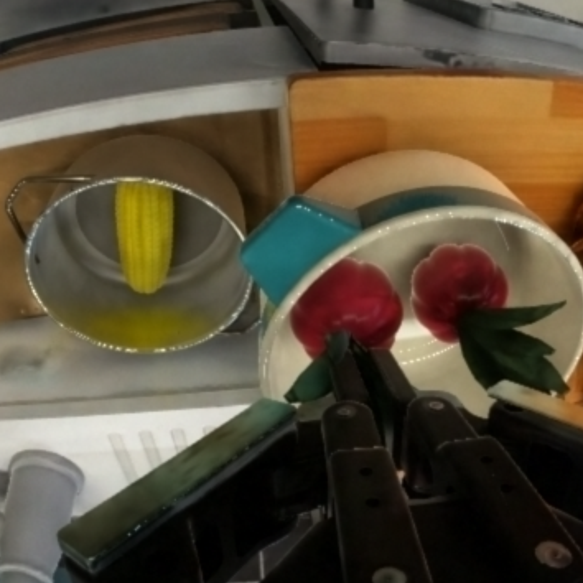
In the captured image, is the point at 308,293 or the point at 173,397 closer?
the point at 308,293

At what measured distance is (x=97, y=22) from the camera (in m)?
0.603

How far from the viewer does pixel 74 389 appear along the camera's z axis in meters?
0.299

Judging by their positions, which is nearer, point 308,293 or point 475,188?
point 475,188

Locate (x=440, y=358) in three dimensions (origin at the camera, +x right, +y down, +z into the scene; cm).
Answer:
(7.3, 3.2, 25.9)

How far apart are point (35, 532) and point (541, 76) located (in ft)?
1.079

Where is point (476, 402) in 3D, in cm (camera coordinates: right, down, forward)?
(8.4, 4.9, 23.4)

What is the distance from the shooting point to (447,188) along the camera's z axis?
0.537 feet

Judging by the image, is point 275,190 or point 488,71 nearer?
point 488,71

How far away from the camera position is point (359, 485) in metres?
0.089

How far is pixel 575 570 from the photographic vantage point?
0.064 metres

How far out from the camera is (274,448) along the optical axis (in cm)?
10.8

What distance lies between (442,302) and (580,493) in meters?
0.107

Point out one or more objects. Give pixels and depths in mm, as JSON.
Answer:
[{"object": "radish", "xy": [442, 285], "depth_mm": 203}, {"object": "yellow corn", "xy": [144, 223], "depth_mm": 283}, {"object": "door", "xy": [470, 20], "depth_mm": 291}]

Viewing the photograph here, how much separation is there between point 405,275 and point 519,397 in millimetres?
121

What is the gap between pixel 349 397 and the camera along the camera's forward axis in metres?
0.134

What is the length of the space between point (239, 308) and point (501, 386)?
19.1 cm

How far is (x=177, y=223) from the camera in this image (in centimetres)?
32.5
